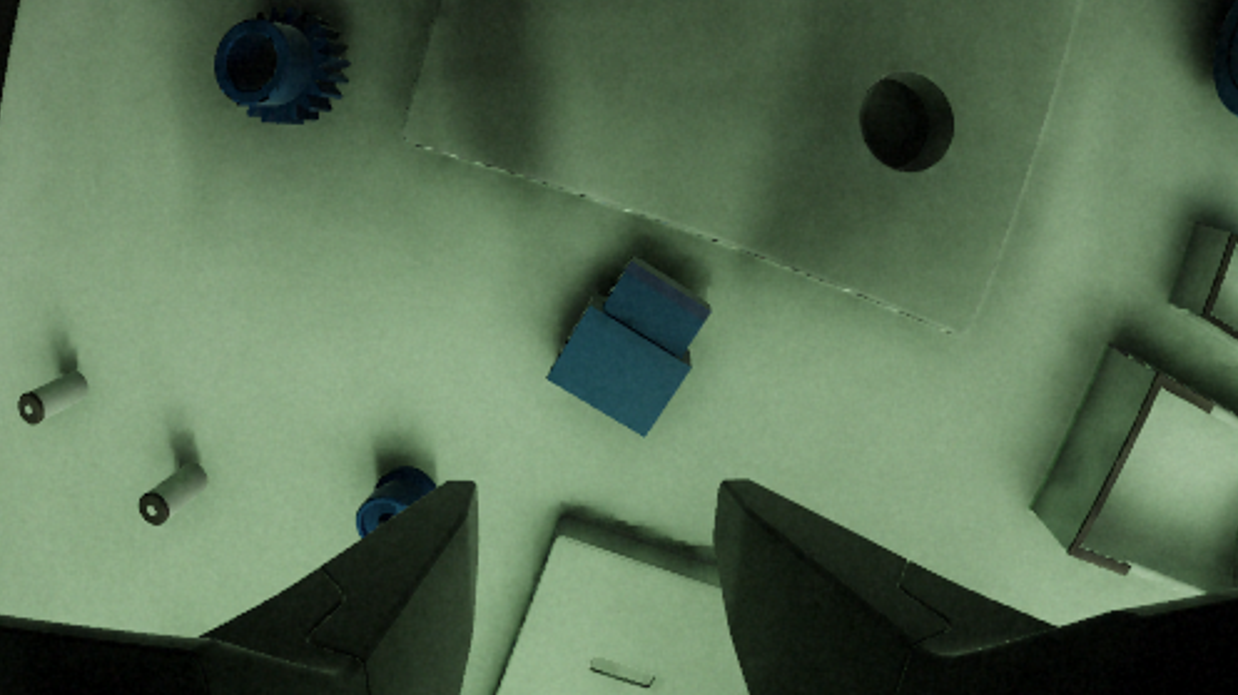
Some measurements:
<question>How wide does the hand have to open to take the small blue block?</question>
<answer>approximately 0.8 inches</answer>
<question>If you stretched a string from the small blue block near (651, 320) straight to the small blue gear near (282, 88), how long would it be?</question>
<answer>approximately 3.0 inches</answer>
